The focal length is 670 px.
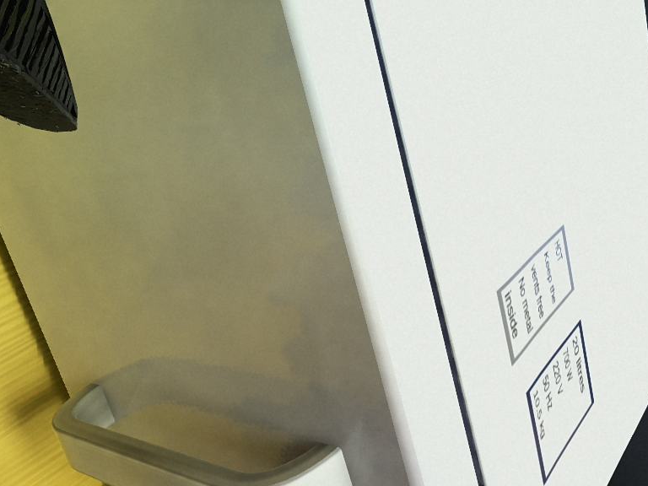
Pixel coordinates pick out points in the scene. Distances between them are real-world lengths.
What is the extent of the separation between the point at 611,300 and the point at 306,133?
225 mm

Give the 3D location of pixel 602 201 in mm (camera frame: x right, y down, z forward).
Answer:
(139, -21, 333)

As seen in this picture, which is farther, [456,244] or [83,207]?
[83,207]

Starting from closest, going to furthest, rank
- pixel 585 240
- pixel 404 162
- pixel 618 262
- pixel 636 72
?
pixel 404 162 → pixel 585 240 → pixel 618 262 → pixel 636 72

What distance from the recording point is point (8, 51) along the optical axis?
0.452ft

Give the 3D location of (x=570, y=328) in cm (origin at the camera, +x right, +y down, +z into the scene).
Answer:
(11.2, 3.9, 30.3)

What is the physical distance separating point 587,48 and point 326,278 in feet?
0.652

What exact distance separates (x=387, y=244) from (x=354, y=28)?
2.51 inches

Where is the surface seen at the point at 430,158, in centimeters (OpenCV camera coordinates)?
(3.5, -2.8, 21.7)

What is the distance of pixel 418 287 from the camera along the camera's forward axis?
0.216m

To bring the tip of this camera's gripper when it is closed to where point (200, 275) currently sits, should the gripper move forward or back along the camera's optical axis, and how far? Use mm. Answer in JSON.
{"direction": "forward", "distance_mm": 50}

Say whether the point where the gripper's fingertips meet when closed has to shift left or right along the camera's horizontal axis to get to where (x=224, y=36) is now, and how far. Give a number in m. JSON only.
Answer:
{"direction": "right", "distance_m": 0.041}

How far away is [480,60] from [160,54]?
11.2cm

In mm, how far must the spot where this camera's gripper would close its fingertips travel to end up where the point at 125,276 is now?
86

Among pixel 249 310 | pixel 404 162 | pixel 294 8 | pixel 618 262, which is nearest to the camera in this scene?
pixel 294 8

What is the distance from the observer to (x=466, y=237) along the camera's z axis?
0.234 m

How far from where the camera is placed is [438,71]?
0.221 metres

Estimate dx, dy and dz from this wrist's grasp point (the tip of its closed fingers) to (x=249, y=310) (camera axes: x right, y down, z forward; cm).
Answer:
(4.3, 0.5, 3.9)

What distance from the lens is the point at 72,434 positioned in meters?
0.298

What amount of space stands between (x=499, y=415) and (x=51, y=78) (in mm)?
191

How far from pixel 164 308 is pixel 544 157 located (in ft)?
0.559

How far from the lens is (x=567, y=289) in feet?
0.984

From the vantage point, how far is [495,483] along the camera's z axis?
0.246 meters

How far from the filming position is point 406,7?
207 millimetres

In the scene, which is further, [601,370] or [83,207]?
[601,370]

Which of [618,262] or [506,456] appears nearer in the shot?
[506,456]

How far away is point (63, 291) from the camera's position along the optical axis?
1.066 feet
